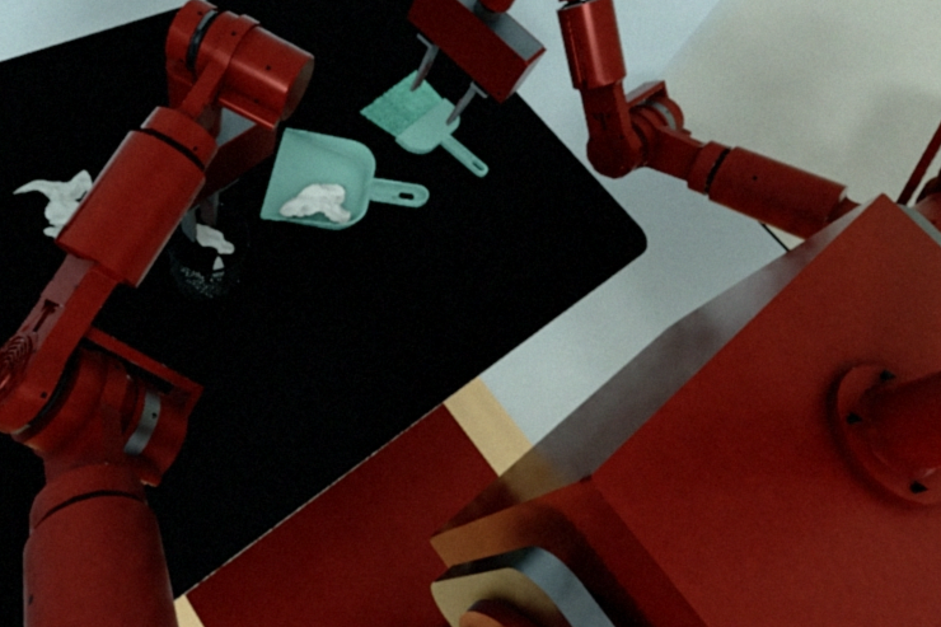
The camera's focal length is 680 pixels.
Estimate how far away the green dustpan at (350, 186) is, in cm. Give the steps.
Physical size ≈ 21.4 cm
Edge pixels: (272, 172), (425, 200)
Size in the image = √((425 − 272)² + (200 − 172)²) = 156 px
Distance = focal length × physical size / size in the image = 680 × 21.4 / 156 = 93.3 cm
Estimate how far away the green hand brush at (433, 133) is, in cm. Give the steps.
Physical size ≈ 19.4 cm
Edge pixels: (387, 91), (480, 176)
Size in the image = √((480 − 387)² + (176 − 91)²) = 126 px
Distance = focal length × physical size / size in the image = 680 × 19.4 / 126 = 104.7 cm
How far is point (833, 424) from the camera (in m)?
0.334
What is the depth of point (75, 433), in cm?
41.9
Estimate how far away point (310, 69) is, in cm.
51.0
